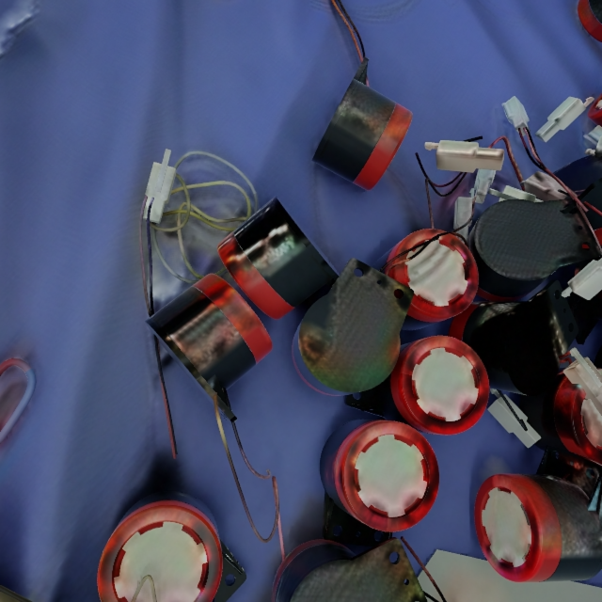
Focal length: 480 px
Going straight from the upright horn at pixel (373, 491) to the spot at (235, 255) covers 134mm.
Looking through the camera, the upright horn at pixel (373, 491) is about 234mm away.
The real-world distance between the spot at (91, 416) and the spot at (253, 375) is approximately 87mm.
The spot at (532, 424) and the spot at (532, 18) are 323mm apart.
